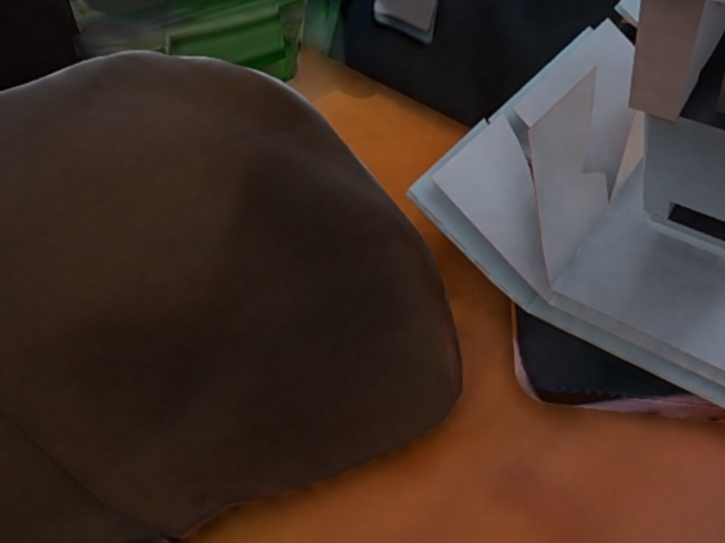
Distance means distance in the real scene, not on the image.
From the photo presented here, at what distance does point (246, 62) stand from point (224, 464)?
19.9 centimetres

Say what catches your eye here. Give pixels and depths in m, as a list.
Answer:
- black phone (549, 379): 0.183 m

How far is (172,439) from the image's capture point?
0.467 ft

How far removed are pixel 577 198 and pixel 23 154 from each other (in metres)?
0.173

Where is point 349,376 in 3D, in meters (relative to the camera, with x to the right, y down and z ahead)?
(-0.003, 0.026, 0.154)

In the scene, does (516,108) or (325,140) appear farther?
(516,108)

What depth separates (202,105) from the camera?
0.624 feet

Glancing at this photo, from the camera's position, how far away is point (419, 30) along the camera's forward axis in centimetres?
28.3

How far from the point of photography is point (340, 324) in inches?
6.05

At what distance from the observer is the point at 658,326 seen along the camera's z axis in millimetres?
189

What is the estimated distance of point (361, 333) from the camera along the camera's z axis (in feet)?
0.511

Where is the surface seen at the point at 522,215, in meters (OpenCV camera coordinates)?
(0.056, -0.020, 0.210)

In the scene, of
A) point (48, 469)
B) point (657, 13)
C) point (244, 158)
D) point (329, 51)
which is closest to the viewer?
point (657, 13)

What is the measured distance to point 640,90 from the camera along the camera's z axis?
9.1cm

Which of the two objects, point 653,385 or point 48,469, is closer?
point 48,469

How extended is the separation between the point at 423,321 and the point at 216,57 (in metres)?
0.173

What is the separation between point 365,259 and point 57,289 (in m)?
0.075

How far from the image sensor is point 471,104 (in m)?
0.287
